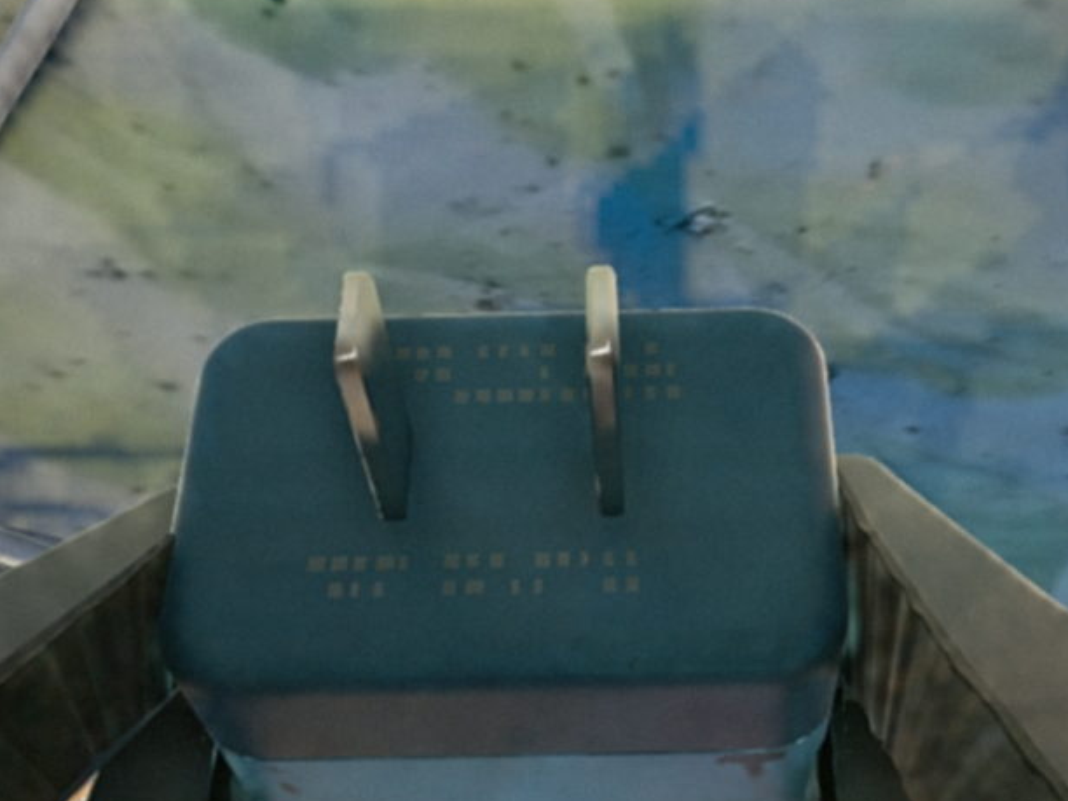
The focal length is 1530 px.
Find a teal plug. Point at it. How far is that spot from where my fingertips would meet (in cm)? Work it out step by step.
Where the fingertips would meet: pixel (533, 547), depth ≈ 11.1 cm
Teal plug: pixel (480, 595), depth ≈ 8.6 cm
Ahead = object depth - fingertip depth = 8.6 - 11.1 = -2.5 cm
Right of the fingertips ≈ -0.1 cm
Down from the fingertips ≈ 0.2 cm
Total distance = √(ahead² + right² + down²) = √((-2.5)² + (-0.1)² + 0.2²) = 2.5 cm
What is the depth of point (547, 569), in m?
0.087
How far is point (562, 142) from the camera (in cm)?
15.4
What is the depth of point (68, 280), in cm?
17.0
